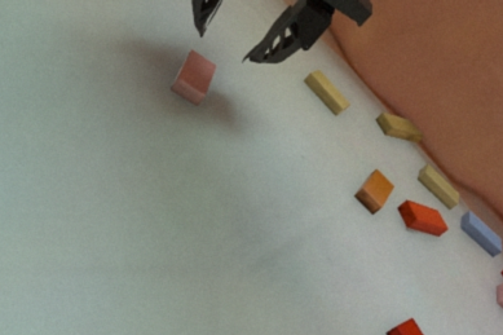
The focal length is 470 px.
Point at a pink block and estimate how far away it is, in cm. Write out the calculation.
Location: (197, 70)
Endpoints: (179, 69), (209, 85)
Apparent size = √((209 - 179)² + (85 - 69)²) = 34 px
True size ≈ 2.8 cm
Depth = focal length × true size / apparent size = 470 × 2.8 / 34 = 38.7 cm
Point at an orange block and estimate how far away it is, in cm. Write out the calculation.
Location: (373, 190)
Endpoints: (364, 181), (385, 202)
Apparent size = √((385 - 364)² + (202 - 181)²) = 30 px
True size ≈ 2.9 cm
Depth = focal length × true size / apparent size = 470 × 2.9 / 30 = 45.4 cm
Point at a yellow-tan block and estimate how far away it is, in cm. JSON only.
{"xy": [385, 122], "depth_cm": 61.5}
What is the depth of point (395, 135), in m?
0.62
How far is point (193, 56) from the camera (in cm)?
42.5
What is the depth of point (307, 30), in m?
0.37
